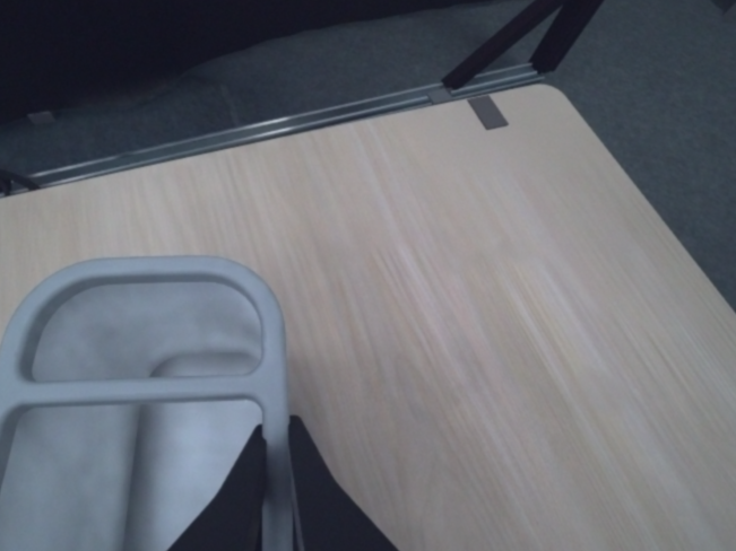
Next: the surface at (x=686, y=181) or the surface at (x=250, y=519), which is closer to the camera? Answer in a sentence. The surface at (x=250, y=519) is the nearer one.
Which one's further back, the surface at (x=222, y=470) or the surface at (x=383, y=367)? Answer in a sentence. It would be the surface at (x=383, y=367).
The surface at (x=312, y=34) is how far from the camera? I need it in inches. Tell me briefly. Roughly 52.0 inches from the viewpoint.
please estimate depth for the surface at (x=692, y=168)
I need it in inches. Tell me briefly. 52.5 inches.
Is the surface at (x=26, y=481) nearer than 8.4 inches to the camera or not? yes
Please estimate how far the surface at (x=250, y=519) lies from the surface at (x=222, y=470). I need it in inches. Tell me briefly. approx 5.2 inches
